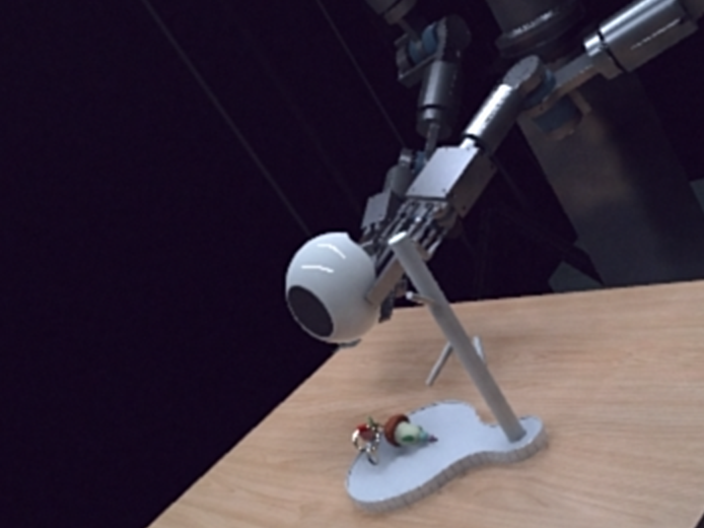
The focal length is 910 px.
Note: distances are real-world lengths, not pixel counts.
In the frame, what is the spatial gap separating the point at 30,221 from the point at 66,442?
20.68 inches

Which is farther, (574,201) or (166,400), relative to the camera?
(166,400)

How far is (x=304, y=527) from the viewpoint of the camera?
103.7 centimetres

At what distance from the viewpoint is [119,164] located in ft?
7.494

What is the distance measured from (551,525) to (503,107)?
548mm

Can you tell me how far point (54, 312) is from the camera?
2.145 metres

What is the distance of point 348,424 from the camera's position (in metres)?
1.214

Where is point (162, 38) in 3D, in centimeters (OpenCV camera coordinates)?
(-47.0, -56.1, 226.7)

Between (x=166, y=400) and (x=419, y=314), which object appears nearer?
(x=419, y=314)

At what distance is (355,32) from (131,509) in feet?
4.761

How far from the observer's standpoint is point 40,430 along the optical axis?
2.101m

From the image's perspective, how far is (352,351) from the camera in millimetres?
1445

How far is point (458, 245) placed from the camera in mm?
2722

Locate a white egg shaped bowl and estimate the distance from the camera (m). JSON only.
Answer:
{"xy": [322, 282], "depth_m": 1.077}

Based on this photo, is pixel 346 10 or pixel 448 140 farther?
pixel 346 10

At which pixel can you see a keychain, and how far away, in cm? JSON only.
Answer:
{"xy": [403, 430], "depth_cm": 102.7}

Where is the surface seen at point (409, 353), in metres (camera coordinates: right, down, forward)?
(0.082, 0.129, 1.312)

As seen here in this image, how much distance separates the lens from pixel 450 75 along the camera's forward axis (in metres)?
1.543

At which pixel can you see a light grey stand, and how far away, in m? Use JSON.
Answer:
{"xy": [413, 481], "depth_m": 0.966}

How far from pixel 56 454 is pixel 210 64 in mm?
1043
